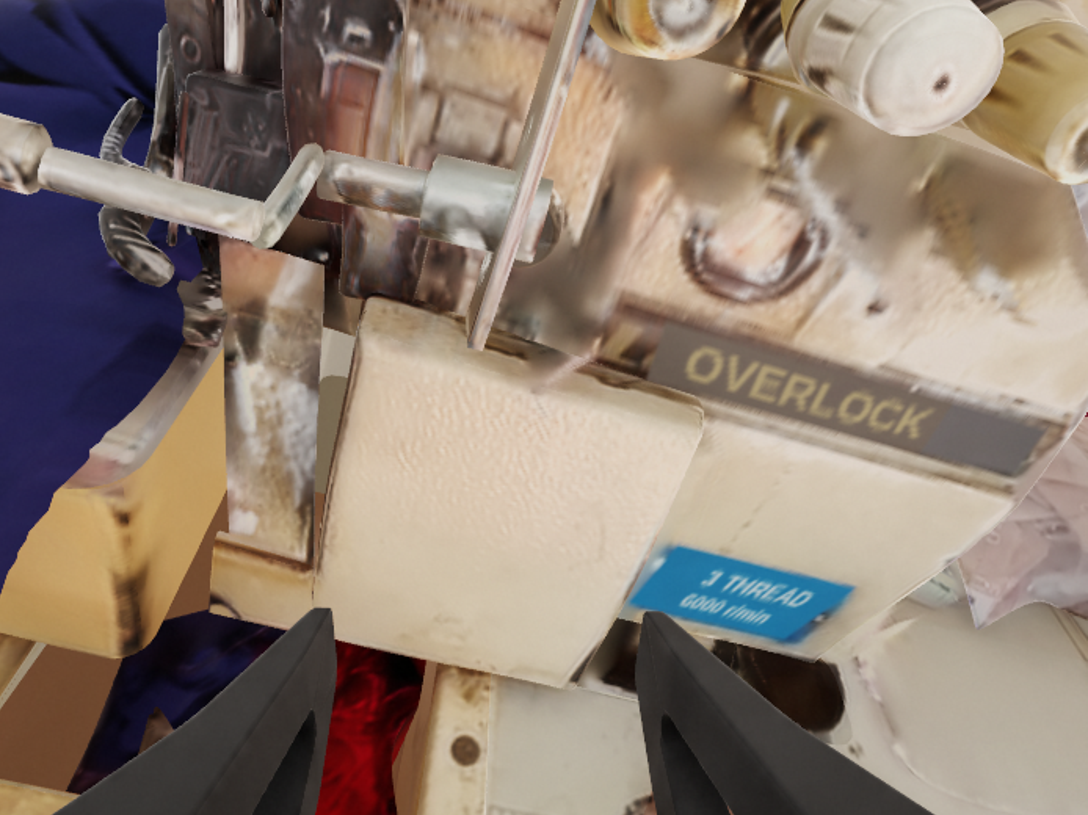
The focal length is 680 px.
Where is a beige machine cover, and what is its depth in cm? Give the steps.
Location: (532, 441)
Endpoints: (226, 426), (648, 556)
Size in the image = sqrt((648 - 226)**2 + (556 - 426)**2) = 442 px
Real size ~ 10.7 cm
Distance from the camera = focal length * real size / size in the image = 680 * 10.7 / 442 = 16.5 cm
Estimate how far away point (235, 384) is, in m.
0.161
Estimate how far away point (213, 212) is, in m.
0.085
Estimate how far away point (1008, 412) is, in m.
0.159
